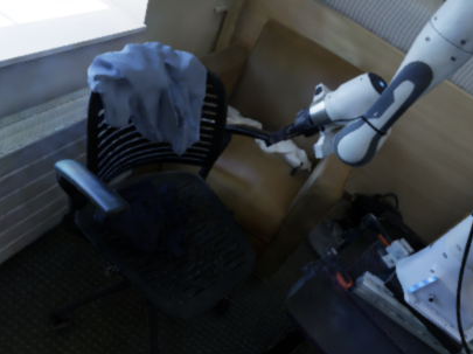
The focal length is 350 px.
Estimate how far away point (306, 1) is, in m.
1.611
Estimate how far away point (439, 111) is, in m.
1.629
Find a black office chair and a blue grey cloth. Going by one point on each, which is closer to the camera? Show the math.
Black office chair: pixel (84, 180), depth ≈ 76.3 cm
Blue grey cloth: pixel (154, 103), depth ≈ 91.1 cm
Comparison: 76.3 < 91.1
Closer: black office chair
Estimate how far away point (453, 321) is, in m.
0.783
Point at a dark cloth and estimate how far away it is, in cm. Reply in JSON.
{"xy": [153, 217], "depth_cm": 102.3}
